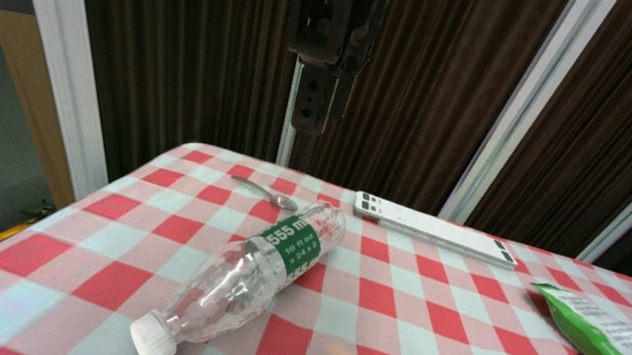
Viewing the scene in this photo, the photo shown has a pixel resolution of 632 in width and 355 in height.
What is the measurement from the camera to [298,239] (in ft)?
0.78

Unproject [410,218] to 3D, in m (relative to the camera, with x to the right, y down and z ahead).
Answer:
(0.154, 0.067, 0.408)

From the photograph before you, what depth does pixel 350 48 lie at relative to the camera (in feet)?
0.45

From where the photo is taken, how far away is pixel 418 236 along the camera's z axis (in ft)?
1.27

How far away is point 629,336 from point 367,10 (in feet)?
1.38

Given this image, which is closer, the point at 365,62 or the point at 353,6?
the point at 353,6

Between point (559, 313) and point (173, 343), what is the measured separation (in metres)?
0.41

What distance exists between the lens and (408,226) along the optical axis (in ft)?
1.27

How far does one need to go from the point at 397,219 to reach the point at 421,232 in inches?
1.59

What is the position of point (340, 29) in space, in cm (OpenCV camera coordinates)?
(1.1, -6.5, 10.9)

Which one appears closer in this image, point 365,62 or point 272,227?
point 365,62

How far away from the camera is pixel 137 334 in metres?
0.15

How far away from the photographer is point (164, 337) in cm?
15.2

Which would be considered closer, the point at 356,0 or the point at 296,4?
the point at 296,4

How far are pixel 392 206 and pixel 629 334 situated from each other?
285mm

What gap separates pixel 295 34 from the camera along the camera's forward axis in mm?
115

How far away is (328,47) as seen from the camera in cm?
11.3
